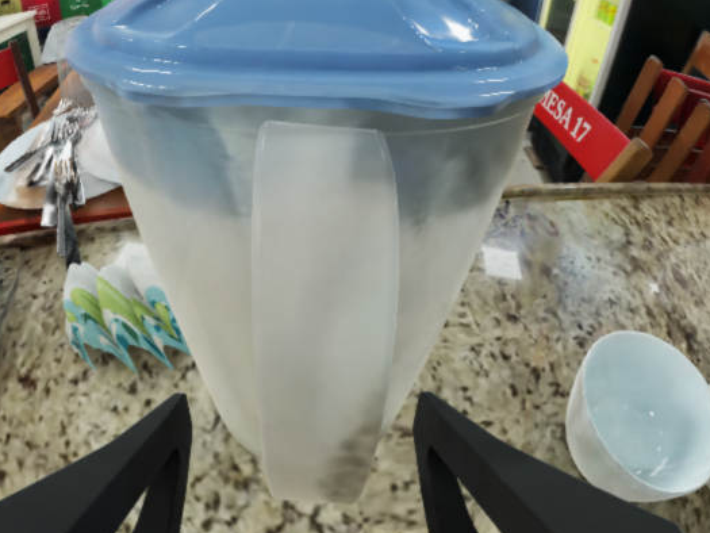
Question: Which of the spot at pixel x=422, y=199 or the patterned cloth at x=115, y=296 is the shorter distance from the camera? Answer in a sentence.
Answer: Of the spot at pixel x=422, y=199 and the patterned cloth at x=115, y=296, the one in front from the camera's view is the spot at pixel x=422, y=199.

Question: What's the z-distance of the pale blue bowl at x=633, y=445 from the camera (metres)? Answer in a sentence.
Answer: From the lens, the pale blue bowl at x=633, y=445 is about 0.284 metres away.

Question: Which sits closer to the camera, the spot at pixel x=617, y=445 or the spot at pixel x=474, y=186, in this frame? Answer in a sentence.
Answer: In this photo, of the spot at pixel x=617, y=445 and the spot at pixel x=474, y=186, the one closer to the camera is the spot at pixel x=474, y=186.

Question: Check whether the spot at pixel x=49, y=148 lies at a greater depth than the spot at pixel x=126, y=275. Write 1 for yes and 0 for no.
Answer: 1

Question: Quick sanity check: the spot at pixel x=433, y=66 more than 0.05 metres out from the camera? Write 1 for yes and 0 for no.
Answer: 1

